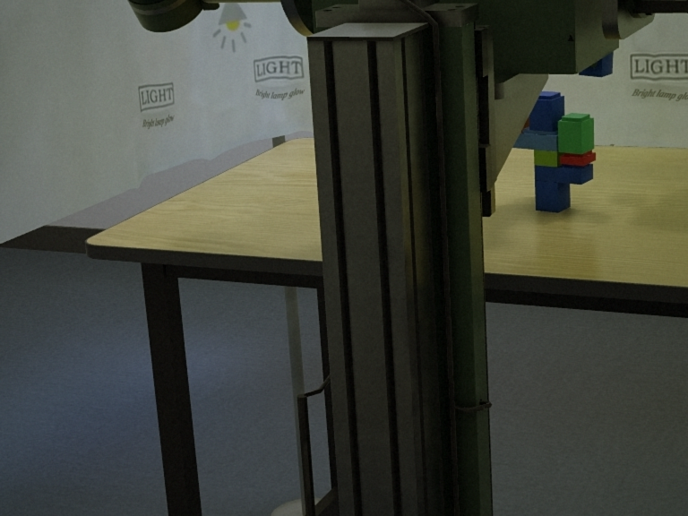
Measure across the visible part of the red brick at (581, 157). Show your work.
True size ≈ 4.4 cm
Opposite edges: (560, 161), (595, 156)
Size in the image = √((595 - 560)² + (161 - 156)²) = 35 px
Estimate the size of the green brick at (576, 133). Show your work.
True size ≈ 5.1 cm
Opposite edges: (576, 112), (576, 153)
Size in the image = 153 - 112 = 41 px
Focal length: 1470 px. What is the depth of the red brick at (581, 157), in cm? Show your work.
Depth = focal length × true size / size in the image = 1470 × 4.4 / 35 = 184.8 cm
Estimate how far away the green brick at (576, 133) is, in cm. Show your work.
Depth = focal length × true size / size in the image = 1470 × 5.1 / 41 = 182.9 cm
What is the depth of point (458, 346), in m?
1.357
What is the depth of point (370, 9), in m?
1.302
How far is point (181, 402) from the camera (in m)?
1.894
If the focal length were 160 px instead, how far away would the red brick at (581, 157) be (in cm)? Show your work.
Depth = focal length × true size / size in the image = 160 × 4.4 / 35 = 20.1 cm
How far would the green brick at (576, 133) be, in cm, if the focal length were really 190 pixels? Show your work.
Depth = focal length × true size / size in the image = 190 × 5.1 / 41 = 23.6 cm
